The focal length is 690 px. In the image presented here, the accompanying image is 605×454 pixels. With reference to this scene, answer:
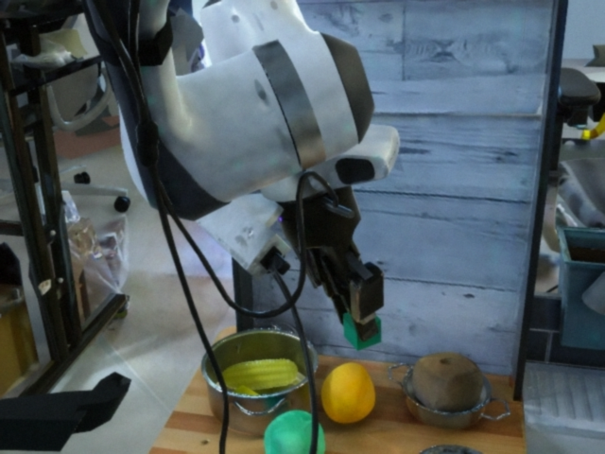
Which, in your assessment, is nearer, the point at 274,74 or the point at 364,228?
the point at 274,74

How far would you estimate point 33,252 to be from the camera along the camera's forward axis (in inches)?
65.44

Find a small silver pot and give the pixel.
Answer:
(439,416)

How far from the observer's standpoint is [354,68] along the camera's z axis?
0.481 m

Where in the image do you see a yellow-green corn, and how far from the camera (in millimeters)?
(248, 375), 827 millimeters

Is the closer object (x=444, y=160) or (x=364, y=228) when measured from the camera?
(x=444, y=160)

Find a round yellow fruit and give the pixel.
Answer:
(353, 392)

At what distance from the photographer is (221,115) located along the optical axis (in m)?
0.461

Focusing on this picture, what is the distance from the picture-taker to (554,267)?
2.318 m

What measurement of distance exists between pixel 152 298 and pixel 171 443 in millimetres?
1474

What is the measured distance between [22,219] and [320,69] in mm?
1346

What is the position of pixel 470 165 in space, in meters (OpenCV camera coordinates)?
(0.185, -0.067, 0.765)

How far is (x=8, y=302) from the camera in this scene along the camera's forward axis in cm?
173.8

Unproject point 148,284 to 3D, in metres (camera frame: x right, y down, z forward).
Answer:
(-0.506, 0.188, 2.288)

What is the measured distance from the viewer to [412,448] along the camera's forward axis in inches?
29.49

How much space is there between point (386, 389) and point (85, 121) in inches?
75.94

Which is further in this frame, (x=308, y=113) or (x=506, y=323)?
(x=506, y=323)

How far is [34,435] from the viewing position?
31.8cm

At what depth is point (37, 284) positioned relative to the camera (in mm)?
1703

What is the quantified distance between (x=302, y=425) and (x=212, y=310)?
4.768 ft
